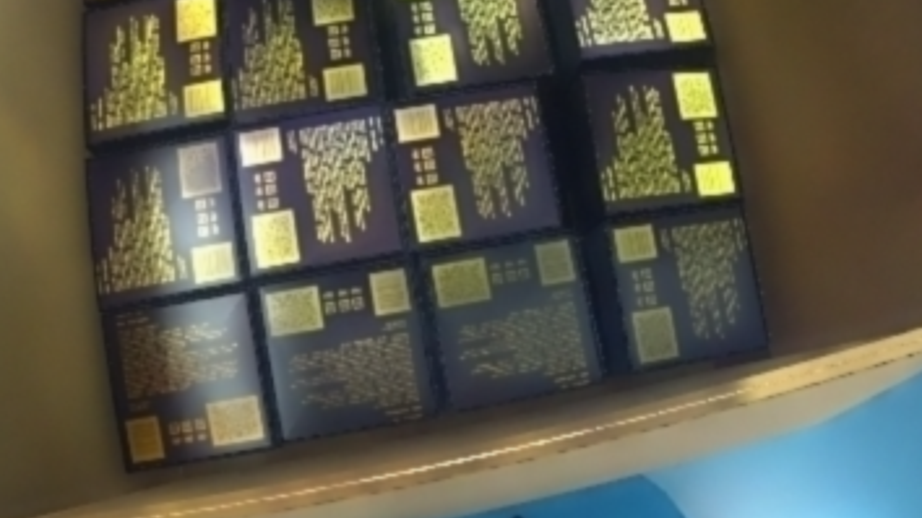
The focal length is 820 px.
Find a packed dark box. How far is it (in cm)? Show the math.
Position in the image: (516, 295)
Edge pixels: (497, 244), (527, 395)
Size in pixels = √((527 − 497)² + (395 − 244)²) = 154 px
Real size ≈ 8.7 cm
Distance from the camera = focal length × real size ÷ size in pixels = 820 × 8.7 ÷ 154 = 46.3 cm
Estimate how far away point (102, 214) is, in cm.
42.2
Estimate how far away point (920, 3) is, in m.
0.32
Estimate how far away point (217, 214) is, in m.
0.44
